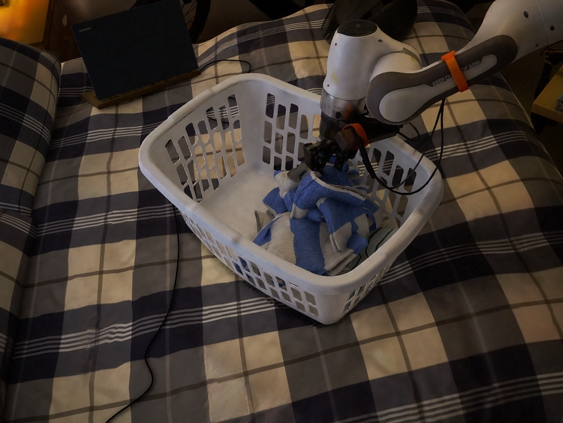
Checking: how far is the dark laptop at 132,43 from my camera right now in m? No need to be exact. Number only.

1.8

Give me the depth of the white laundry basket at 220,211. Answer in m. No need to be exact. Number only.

1.5

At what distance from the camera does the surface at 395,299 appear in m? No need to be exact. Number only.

1.3

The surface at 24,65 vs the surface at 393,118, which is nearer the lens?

surface at 393,118

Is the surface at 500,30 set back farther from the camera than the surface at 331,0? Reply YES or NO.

NO

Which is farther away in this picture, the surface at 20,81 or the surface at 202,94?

surface at 20,81

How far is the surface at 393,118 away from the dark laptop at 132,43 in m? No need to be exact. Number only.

1.0

